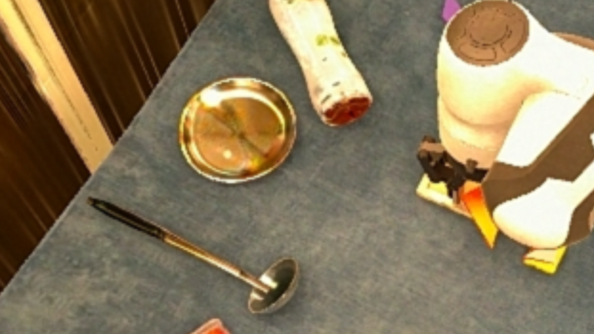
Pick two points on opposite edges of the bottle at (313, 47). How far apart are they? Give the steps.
True size ≈ 5.3 cm
Endpoints: (296, 56), (337, 36)
Size in the image = √((337 - 296)² + (56 - 36)²) = 46 px
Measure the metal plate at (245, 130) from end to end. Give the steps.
True size ≈ 13.3 cm
Endpoints: (180, 129), (295, 129)
Size in the image = 295 - 180 = 115 px
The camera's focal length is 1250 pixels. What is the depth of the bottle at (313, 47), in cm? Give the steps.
Distance from the camera = focal length × true size / size in the image = 1250 × 5.3 / 46 = 144.0 cm
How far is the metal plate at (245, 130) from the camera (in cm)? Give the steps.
Distance from the camera = focal length × true size / size in the image = 1250 × 13.3 / 115 = 144.6 cm
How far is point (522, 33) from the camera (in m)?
1.031
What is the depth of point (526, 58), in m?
1.031
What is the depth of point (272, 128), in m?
1.446
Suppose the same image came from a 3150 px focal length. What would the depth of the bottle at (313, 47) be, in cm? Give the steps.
Distance from the camera = focal length × true size / size in the image = 3150 × 5.3 / 46 = 362.9 cm
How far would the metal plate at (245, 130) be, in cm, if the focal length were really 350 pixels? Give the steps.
Distance from the camera = focal length × true size / size in the image = 350 × 13.3 / 115 = 40.5 cm
